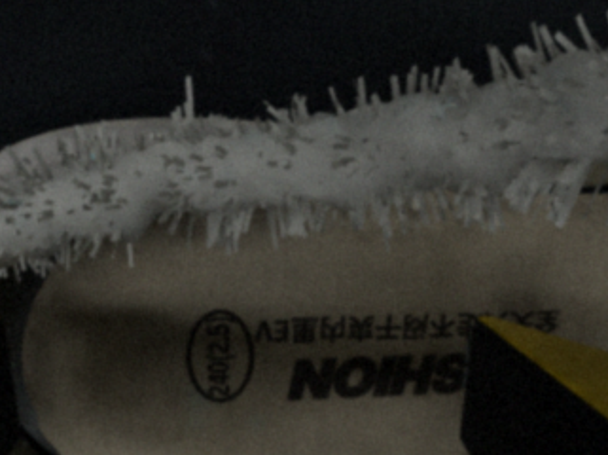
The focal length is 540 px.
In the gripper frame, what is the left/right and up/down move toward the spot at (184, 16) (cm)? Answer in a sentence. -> To center the spot at (184, 16) on the tool axis, the gripper moves 1 centimeter left and 6 centimeters up.
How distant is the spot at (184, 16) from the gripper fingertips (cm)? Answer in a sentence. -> The spot at (184, 16) is located 7 centimeters from the end effector's fingertips.
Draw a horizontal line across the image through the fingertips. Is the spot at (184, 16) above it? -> Yes.
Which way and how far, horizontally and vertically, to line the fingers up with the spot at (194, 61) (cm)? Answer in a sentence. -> For a straight-on approach to the spot at (194, 61), shift the end effector 1 centimeter left and 5 centimeters up.
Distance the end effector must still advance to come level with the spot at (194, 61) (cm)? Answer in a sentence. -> Depth-wise, along the approach, the spot at (194, 61) lies in front of the fingers by 3 centimeters.
